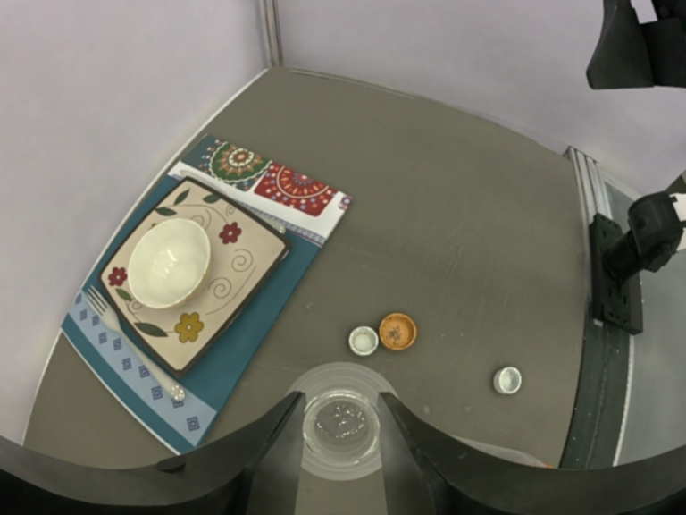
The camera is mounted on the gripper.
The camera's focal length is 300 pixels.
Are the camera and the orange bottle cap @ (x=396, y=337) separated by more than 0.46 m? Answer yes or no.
no

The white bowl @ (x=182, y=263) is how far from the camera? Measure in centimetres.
33.6 cm

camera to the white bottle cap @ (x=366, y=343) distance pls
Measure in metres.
0.315 m

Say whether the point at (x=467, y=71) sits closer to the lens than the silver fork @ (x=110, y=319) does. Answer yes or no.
no

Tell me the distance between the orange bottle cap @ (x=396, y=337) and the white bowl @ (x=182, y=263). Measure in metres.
0.274 m

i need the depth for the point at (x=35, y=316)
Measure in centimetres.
27.8 cm

